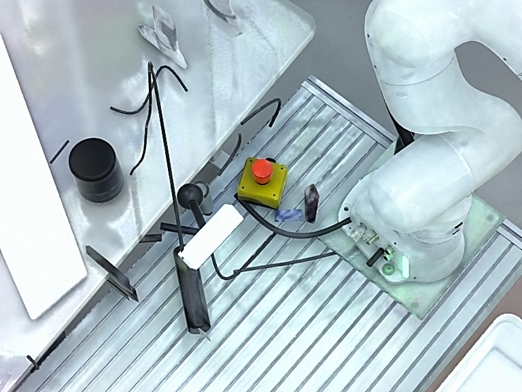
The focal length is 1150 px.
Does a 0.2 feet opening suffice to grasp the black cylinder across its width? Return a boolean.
false

